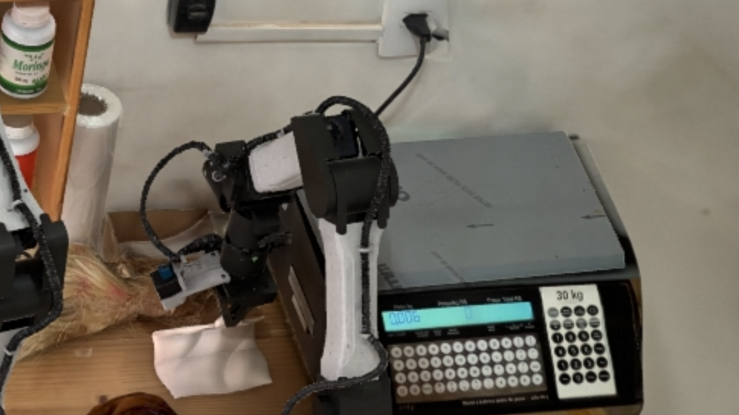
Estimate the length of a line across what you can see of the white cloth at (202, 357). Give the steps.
Actual size ≈ 14.1 cm
Endpoints: (154, 364), (259, 350)
Size in pixels = √((259 - 154)² + (364 - 350)²) = 106 px
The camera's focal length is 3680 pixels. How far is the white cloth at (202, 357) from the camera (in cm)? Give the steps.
Distance from the camera = focal length × actual size / size in pixels = 3680 × 14.1 / 106 = 489.5 cm
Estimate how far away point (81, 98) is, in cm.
453.0
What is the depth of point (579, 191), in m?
4.665
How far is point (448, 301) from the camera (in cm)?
452.5
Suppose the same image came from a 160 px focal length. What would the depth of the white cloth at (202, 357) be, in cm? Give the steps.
Distance from the camera = focal length × actual size / size in pixels = 160 × 14.1 / 106 = 21.3 cm
